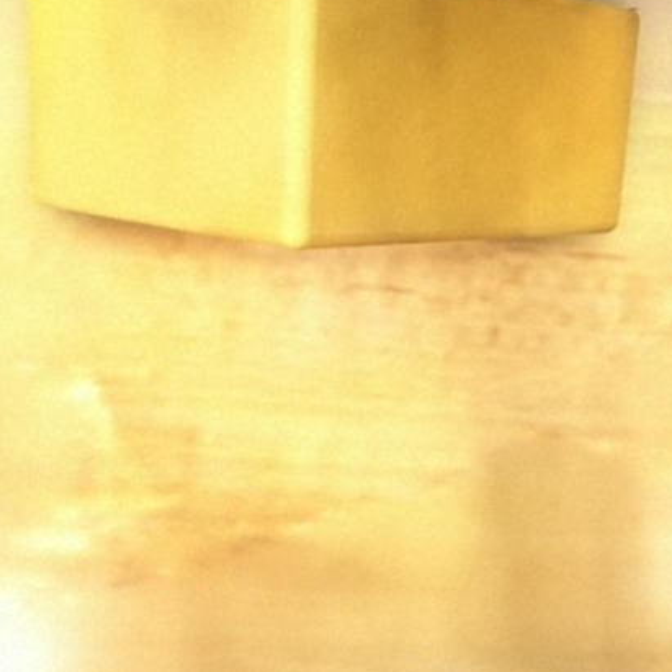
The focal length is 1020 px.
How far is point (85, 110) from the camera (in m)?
0.159
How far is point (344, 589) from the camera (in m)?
0.184
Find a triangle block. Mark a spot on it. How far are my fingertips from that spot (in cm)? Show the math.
Where the fingertips would meet: at (306, 438), depth ≈ 9.3 cm
Triangle block: at (404, 103), depth ≈ 13.4 cm
Forward = object depth - fingertip depth = 13.4 - 9.3 = 4.1 cm
Right of the fingertips ≈ 1.0 cm
Down from the fingertips ≈ -3.9 cm
Distance = sqrt(forward^2 + right^2 + down^2) = sqrt(4.1^2 + 1.0^2 + (-3.9)^2) = 5.7 cm
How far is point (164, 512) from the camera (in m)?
0.182
